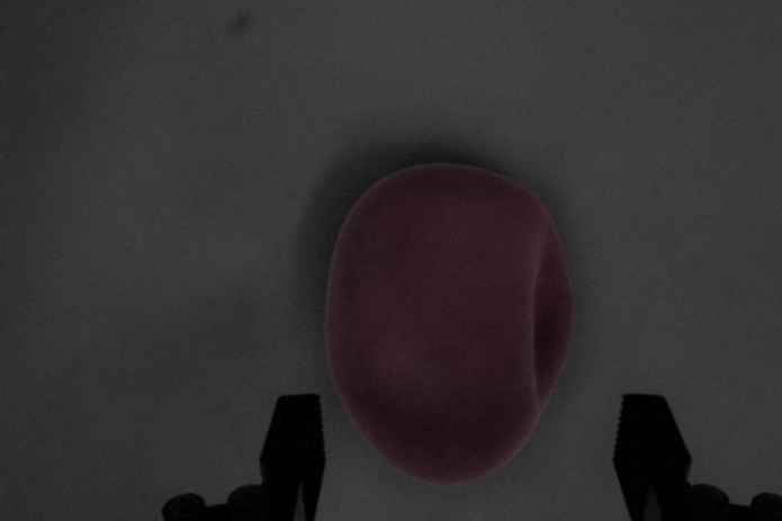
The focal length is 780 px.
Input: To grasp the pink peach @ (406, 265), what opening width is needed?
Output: 6.0 centimeters
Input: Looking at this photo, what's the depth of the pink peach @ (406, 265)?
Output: 16.1 centimeters
